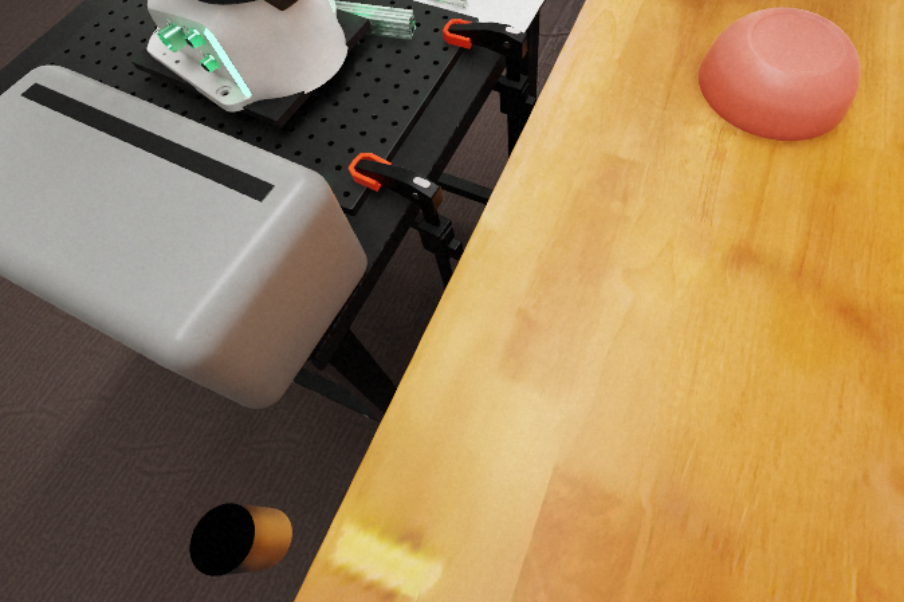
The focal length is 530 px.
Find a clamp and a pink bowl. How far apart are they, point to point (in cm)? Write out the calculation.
Clamp: pixel (514, 38), depth ≈ 59.8 cm
Pink bowl: pixel (769, 69), depth ≈ 54.8 cm
Offset in the image plane ≈ 26.6 cm
Depth offset = 59.8 - 54.8 = 5.0 cm
Straight-line distance = √(offset in the image plane² + depth offset²) = √(26.6² + 5.0²) = 27.1 cm
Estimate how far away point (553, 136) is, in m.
0.592
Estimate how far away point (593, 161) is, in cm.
57.4
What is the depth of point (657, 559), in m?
0.397
